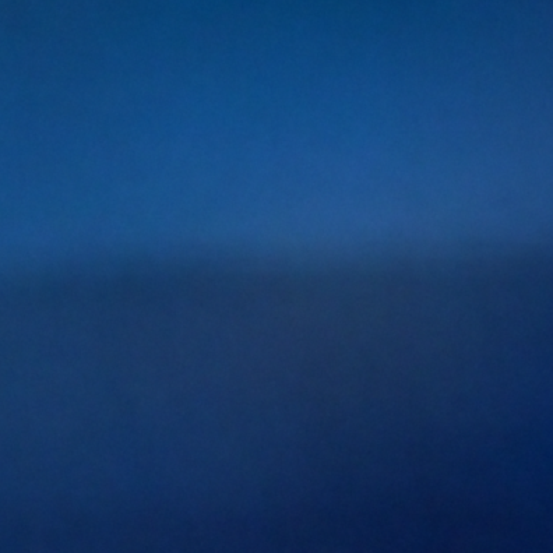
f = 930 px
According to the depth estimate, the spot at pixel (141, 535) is 104 centimetres from the camera.
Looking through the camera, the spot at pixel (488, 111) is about 99 centimetres away.
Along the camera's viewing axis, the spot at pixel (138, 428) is 103 centimetres out.
